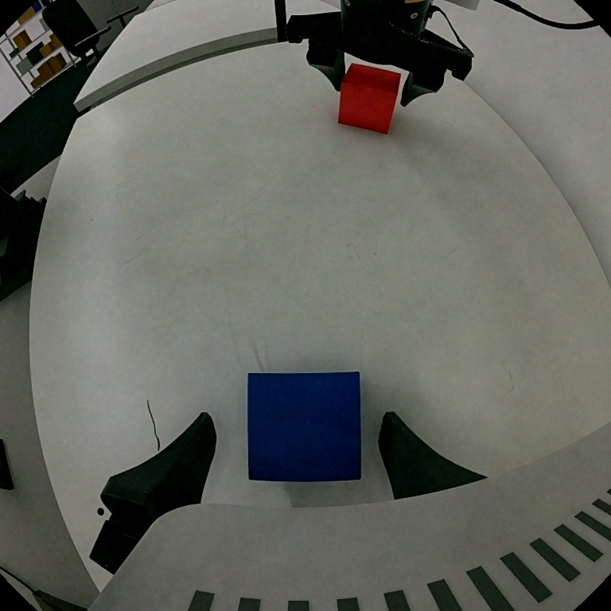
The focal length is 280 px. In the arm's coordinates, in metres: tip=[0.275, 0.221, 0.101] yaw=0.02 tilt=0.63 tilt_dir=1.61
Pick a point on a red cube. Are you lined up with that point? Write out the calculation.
Red cube: pixel (367, 102)
Spot straight below the gripper: (298, 427)
Error right in the picture ≈ 0.061 m
Error up in the picture ≈ 0.256 m
Picture right, in the arm's axes = (cos(yaw), sin(yaw)) = (cos(0.02), sin(0.02)) = (1.000, 0.020)
Picture up, in the arm's axes = (-sin(yaw), cos(yaw)) = (-0.020, 1.000)
Move = error right × picture right + error up × picture up = 0.061 × (1.000, 0.020) + 0.256 × (-0.020, 1.000) = (0.056, 0.257) m
New position = tip + move = (0.275, 0.221) + (0.056, 0.257) = (0.331, 0.478) m
Distance to move = √(0.056² + 0.257²) = 0.263 m
Lined up (within 0.02 m)? 0.263 ≥ 0.02, so no
